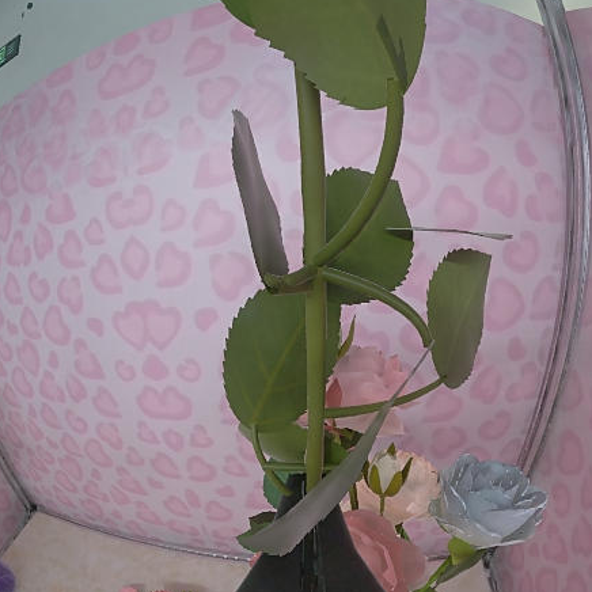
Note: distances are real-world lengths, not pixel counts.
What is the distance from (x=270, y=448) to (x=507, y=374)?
1.440ft

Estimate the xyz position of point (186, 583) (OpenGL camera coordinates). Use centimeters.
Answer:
(-21.7, -54.7, -45.1)

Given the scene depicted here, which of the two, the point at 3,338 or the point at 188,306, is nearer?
the point at 188,306

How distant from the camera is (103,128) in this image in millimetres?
397

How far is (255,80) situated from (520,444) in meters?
0.66

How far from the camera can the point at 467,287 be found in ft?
0.33

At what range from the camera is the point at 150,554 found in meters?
0.51

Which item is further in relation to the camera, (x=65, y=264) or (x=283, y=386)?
(x=65, y=264)

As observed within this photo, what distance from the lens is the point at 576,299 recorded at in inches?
13.19

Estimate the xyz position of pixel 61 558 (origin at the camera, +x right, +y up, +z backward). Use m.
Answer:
(-0.544, -0.573, -0.453)

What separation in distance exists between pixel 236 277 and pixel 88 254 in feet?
0.79

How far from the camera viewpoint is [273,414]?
0.264 feet

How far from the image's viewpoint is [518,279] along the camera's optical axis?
1.222 ft

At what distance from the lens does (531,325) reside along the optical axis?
0.38m

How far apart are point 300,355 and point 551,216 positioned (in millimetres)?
442

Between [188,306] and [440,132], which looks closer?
[440,132]

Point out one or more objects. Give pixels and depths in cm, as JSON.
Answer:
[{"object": "pale blue flower", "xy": [503, 513], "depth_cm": 12.5}]

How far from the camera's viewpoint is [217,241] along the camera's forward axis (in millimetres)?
417
